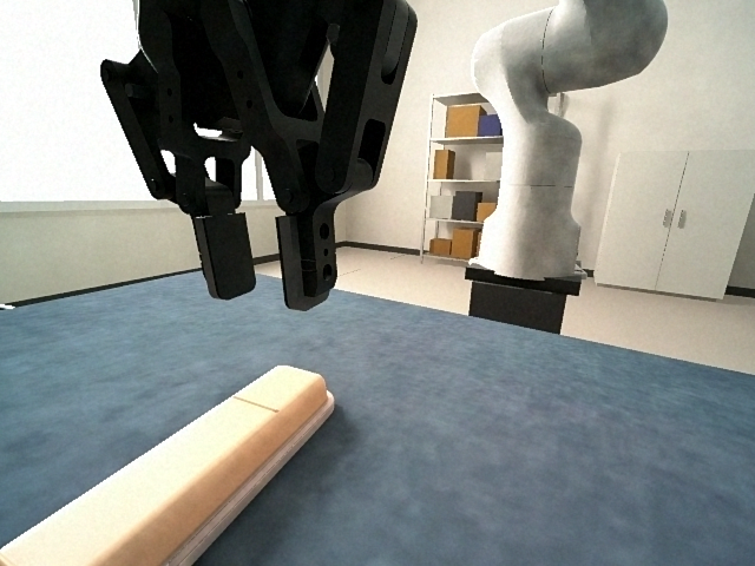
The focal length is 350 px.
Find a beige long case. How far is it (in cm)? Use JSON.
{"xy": [103, 522], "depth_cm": 12.2}
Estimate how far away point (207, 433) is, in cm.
16.8
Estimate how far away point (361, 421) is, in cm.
21.7
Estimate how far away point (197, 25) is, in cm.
12.0
